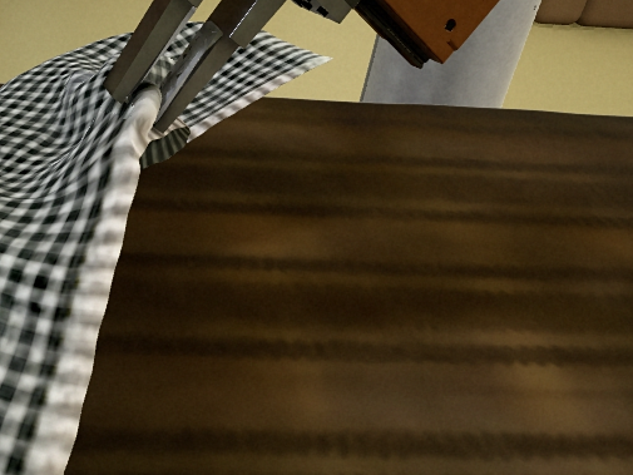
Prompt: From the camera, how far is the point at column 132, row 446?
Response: 29.2 cm

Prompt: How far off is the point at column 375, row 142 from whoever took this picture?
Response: 54.0 cm

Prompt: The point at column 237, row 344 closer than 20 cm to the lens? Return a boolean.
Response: false

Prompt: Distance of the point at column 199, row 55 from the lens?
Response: 23.5 cm

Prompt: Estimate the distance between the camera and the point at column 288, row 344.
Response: 35.9 cm

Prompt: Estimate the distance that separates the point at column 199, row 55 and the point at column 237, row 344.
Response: 16.5 cm

